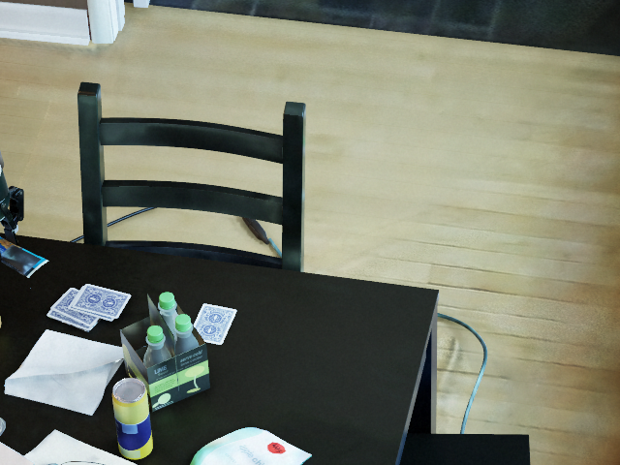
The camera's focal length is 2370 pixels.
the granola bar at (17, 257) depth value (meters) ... 4.17
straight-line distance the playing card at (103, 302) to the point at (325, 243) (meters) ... 1.25
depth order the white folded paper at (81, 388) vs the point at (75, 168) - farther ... point at (75, 168)
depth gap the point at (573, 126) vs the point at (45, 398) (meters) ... 1.60
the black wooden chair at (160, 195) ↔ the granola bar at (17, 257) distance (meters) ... 0.29
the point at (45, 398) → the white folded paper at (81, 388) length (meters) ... 0.06
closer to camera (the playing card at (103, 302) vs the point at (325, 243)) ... playing card at (103, 302)
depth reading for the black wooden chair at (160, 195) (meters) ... 4.27
